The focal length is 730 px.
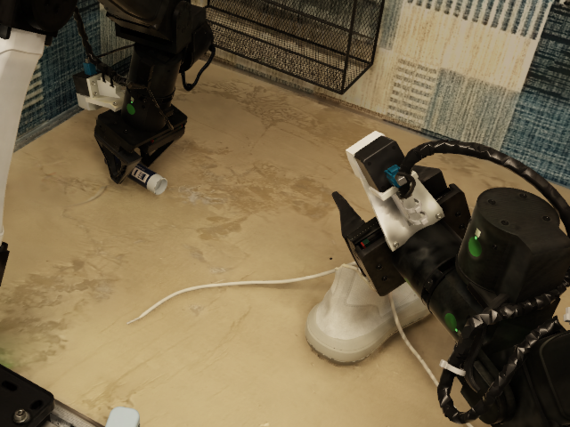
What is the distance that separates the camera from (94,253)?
879 millimetres

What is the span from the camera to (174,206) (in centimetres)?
96.7

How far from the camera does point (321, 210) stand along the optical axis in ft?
3.274

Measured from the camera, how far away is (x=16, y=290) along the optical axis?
32.25 inches

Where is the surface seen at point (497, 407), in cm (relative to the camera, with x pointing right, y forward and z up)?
(14.0, 48.4, -12.8)

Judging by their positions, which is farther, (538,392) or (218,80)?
(218,80)

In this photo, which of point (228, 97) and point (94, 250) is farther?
point (228, 97)

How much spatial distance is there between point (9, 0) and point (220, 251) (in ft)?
1.402

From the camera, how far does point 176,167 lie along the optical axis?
3.403 feet

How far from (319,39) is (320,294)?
50.7 centimetres

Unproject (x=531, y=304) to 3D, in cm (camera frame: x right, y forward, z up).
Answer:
(16.7, 49.8, -6.2)

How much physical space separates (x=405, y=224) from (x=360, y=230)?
4.1cm

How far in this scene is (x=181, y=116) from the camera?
956mm

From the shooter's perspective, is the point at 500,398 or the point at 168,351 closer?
the point at 500,398

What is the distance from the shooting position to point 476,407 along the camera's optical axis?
47.8cm

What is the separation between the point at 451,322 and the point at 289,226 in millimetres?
431

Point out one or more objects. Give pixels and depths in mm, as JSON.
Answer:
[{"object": "black mesh shelf organizer", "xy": [317, 84], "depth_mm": 1115}, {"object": "white shoelace", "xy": [308, 277], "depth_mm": 849}]

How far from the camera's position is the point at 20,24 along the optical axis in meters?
0.572
